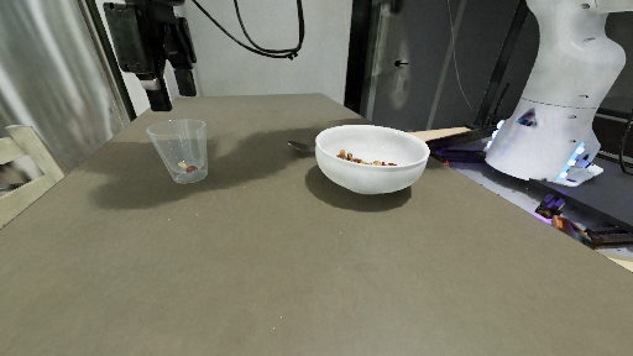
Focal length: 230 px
- Quick sanity check: the white bowl at pixel (408,167) more than 40 centimeters out from the camera? Reply YES or NO.
- NO
- which is nearer, the clear cup at pixel (176,144) or pixel (139,326)
- pixel (139,326)
- What's the depth of pixel (621,55) in this frame? A rough figure will do.
- approx. 36 centimeters
- Can you tell how far pixel (276,251) is from the camera? A rough figure will do.
- approx. 25 centimeters
- what is distance of pixel (24,302) to the camera
A rough figure will do.
- approx. 19 centimeters
